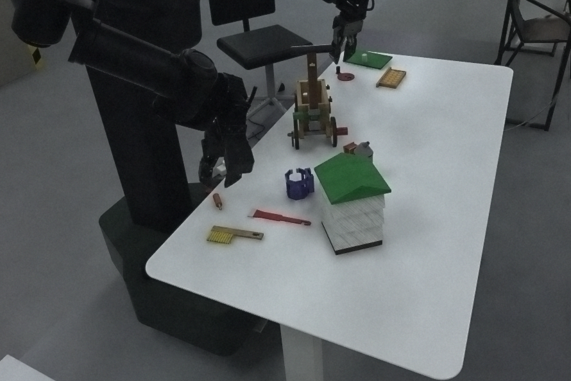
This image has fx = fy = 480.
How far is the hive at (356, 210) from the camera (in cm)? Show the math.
True size ~ 18.7 cm
Edges: (349, 153), (361, 249)
Size in the image = sqrt((361 - 349)**2 + (249 - 153)**2) = 97 px
Depth = focal length * true size / size in the image = 480 * 18.7 / 97 = 92.5 cm
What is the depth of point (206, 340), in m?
1.482
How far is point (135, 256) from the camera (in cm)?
161.7
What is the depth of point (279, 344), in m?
1.664
